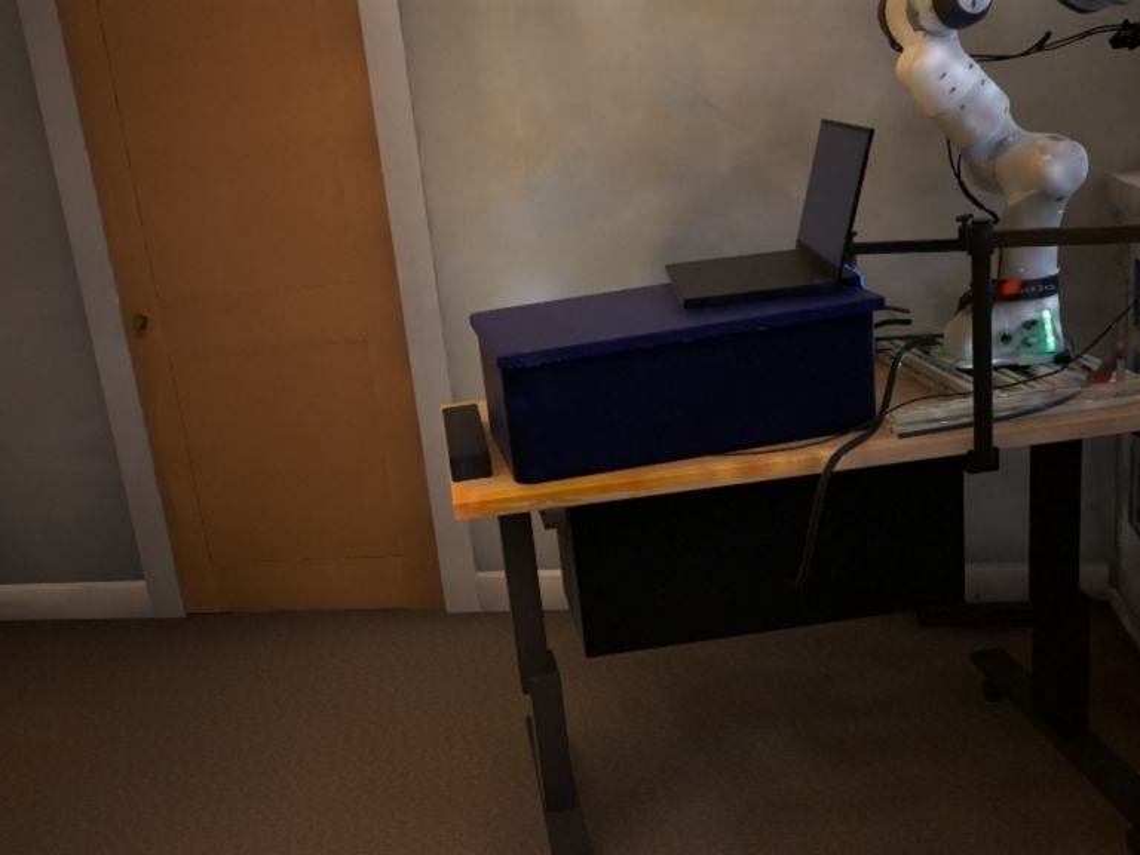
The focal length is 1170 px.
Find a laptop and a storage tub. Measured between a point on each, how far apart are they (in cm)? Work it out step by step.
Laptop: at (777, 270), depth ~ 209.1 cm
Storage tub: at (630, 392), depth ~ 188.2 cm
Gap across the image ~ 36.9 cm
Depth gap = 209.1 - 188.2 = 20.9 cm
Distance = sqrt(gap across the image**2 + depth gap**2) = sqrt(36.9**2 + 20.9**2) = 42.4 cm
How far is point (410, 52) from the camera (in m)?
2.99
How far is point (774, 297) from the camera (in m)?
1.95
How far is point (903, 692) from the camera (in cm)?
271.5
